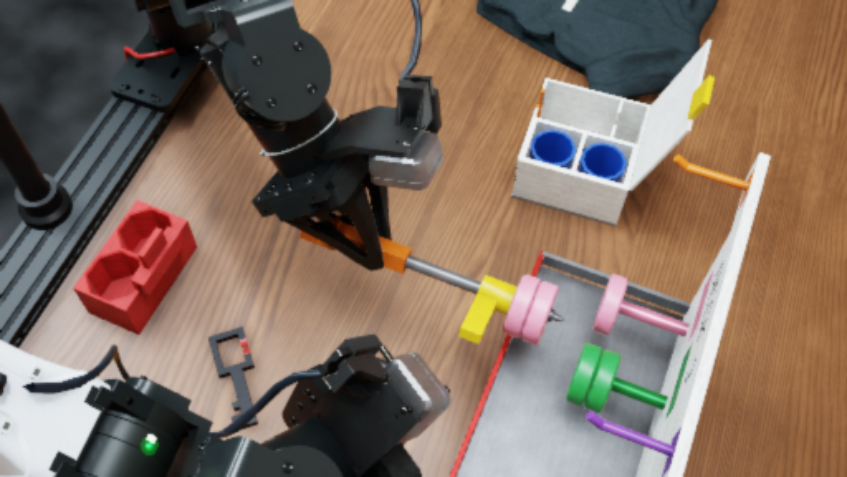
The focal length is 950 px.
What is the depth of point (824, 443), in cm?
82.0
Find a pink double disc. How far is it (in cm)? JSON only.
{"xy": [540, 310], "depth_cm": 68.3}
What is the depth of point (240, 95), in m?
0.564
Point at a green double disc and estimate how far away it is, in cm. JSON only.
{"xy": [589, 353], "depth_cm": 69.5}
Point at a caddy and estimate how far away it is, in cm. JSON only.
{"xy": [139, 236], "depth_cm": 90.5}
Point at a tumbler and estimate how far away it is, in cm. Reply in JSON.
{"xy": [604, 168], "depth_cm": 93.5}
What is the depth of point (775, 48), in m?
1.055
